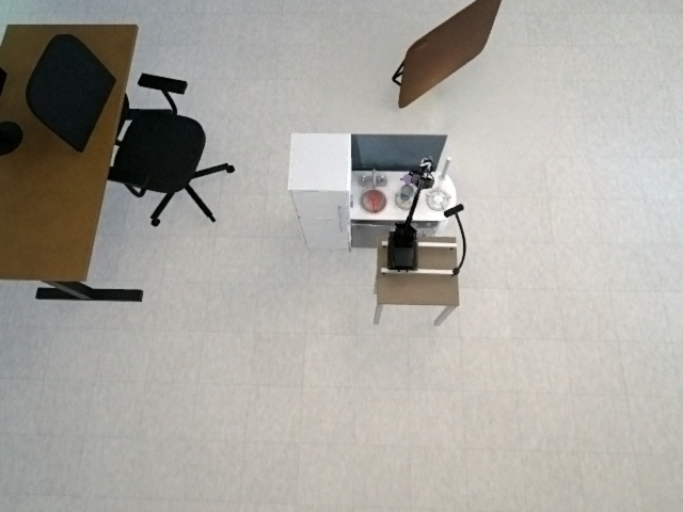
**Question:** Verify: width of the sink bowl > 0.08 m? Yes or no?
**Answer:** yes

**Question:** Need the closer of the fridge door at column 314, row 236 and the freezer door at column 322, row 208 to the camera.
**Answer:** the freezer door

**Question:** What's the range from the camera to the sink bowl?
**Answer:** 2.65 m

